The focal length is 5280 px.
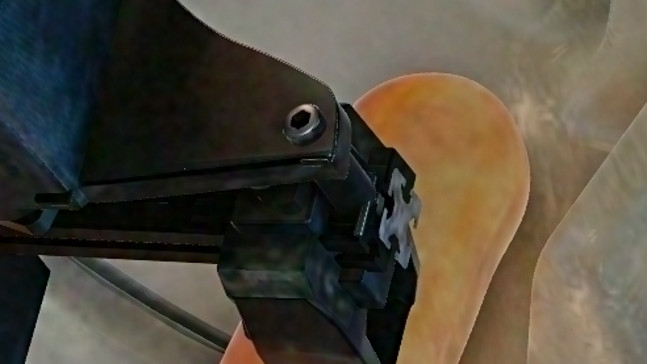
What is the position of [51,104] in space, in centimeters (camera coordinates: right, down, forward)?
(-3.6, -1.0, 69.4)

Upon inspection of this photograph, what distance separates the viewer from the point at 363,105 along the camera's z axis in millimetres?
816

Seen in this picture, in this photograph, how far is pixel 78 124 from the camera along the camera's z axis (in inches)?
27.57

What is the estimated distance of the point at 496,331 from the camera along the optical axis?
81.2 centimetres

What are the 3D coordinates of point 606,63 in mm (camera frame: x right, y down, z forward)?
(45, -19, 838)

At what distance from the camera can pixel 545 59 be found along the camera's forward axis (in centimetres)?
85.3

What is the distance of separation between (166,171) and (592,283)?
0.339ft

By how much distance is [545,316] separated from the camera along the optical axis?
2.575ft

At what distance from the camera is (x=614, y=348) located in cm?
77.8

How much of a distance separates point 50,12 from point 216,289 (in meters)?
0.14

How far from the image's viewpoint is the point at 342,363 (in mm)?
717

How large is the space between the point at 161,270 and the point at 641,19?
0.278 feet

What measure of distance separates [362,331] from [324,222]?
2.0 centimetres

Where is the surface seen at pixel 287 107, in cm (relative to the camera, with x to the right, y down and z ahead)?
(-0.5, -1.0, 69.2)

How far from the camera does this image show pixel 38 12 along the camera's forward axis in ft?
2.26

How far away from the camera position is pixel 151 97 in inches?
27.64
